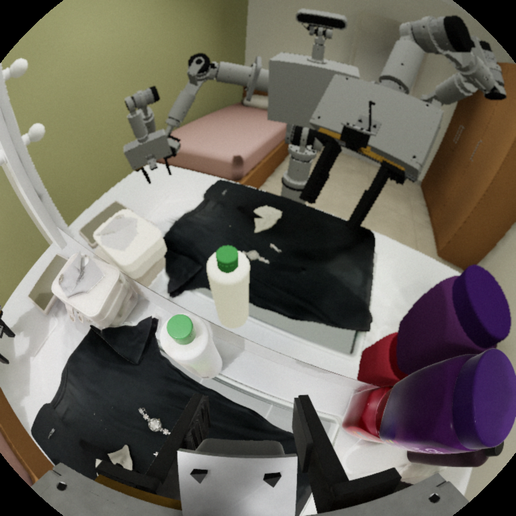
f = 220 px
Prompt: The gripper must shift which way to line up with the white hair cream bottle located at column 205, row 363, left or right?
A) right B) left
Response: B

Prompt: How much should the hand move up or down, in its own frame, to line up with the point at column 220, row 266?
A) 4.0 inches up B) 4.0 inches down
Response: A

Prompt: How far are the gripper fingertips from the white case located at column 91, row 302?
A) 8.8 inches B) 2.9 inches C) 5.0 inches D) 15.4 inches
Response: D

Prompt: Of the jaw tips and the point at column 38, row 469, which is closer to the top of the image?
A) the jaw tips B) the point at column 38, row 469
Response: A

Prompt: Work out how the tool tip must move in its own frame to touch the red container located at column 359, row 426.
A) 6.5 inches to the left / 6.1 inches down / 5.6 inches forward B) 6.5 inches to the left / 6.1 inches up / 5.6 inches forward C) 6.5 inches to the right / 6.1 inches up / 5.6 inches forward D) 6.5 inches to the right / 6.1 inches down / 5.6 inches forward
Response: D

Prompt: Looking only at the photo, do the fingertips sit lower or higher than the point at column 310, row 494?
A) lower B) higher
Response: B

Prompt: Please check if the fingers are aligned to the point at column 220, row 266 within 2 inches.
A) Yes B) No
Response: B

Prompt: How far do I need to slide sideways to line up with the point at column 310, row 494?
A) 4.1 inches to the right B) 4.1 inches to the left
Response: A

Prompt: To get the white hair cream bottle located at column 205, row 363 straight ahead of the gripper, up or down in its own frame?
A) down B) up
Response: A

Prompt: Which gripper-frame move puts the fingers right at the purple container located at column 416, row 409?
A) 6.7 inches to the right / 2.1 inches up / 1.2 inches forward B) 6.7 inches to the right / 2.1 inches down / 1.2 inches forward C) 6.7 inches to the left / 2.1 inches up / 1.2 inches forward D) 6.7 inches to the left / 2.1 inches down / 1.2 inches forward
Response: B

